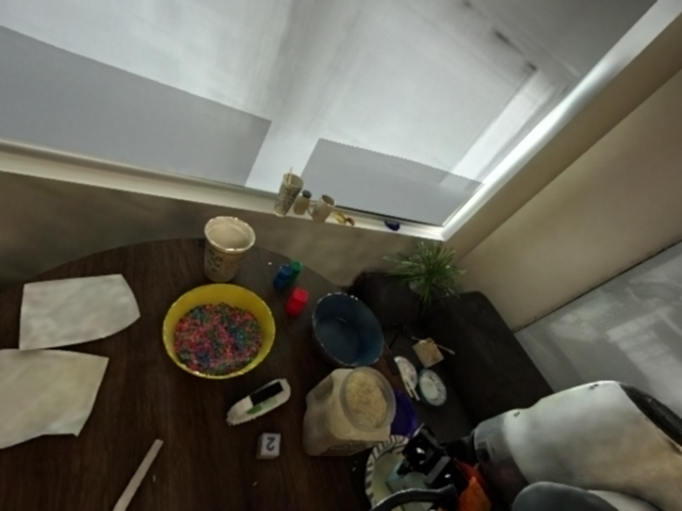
**So which is further, the dark blue bowl located at column 340, row 326 or the yellow bowl located at column 199, row 296?**
The dark blue bowl.

**So which is further, the white patterned paper cup located at column 234, row 234 or the green plant located at column 431, row 269?**
The green plant.

**So which is further, the surface at column 658, row 83 or the surface at column 605, row 382?**
The surface at column 658, row 83.

**So which is further, the surface at column 86, row 204 or the surface at column 216, row 483?**
The surface at column 86, row 204.

**So which is further, the surface at column 556, row 284 or the surface at column 664, row 202?**
The surface at column 556, row 284.

**Estimate depth: the surface at column 167, row 282. Use cm. No need to be exact.**
54 cm.

**Taking depth into account, what's the distance between the yellow bowl located at column 199, row 296 and the white patterned paper cup located at column 234, row 234? Use cm. No need to be exact.**
15 cm.

